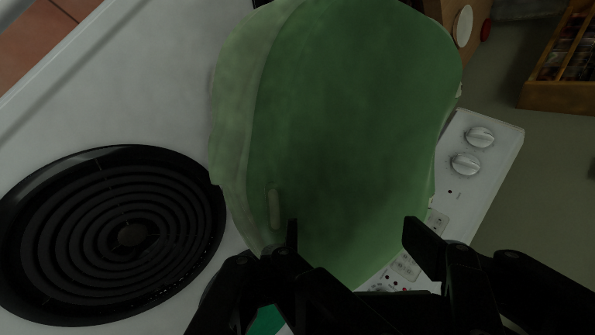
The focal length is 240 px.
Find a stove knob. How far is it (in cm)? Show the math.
Location: (467, 167)
Edge pixels: (466, 153), (466, 176)
Apparent span = 176 − 153 = 23 px
Physical span ≈ 5.1 cm
Depth = focal length × physical span / apparent span = 240 × 5.1 / 23 = 53.2 cm
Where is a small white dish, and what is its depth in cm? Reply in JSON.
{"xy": [463, 25], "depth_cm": 70.9}
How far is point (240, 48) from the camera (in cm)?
16.9
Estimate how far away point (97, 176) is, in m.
0.26
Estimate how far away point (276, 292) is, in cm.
10.6
